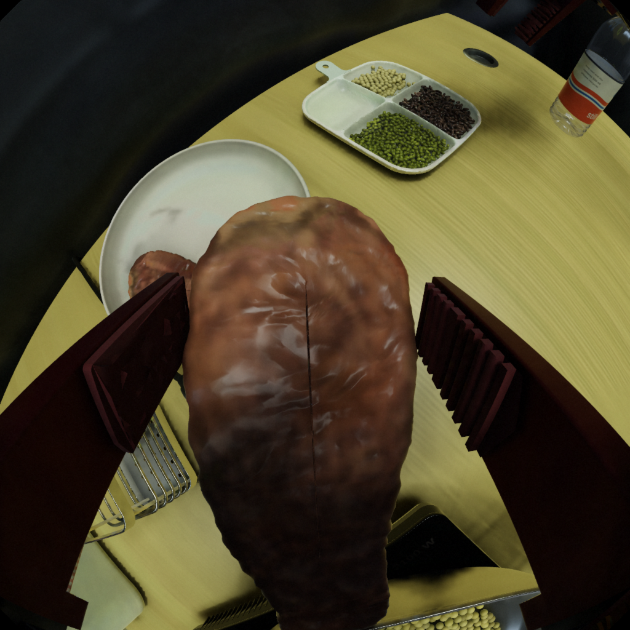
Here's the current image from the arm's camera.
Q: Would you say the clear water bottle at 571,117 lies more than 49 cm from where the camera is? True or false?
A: False.
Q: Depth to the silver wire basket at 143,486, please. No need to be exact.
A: 21 cm.
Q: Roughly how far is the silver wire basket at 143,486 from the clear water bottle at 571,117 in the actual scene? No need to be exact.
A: 65 cm.
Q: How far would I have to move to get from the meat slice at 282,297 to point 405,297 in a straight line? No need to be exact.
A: 4 cm.
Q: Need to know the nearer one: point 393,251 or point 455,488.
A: Point 393,251.
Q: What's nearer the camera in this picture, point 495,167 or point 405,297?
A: Point 405,297.
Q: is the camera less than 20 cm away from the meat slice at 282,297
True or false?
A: True.
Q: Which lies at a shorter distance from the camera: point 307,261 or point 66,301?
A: Point 307,261.
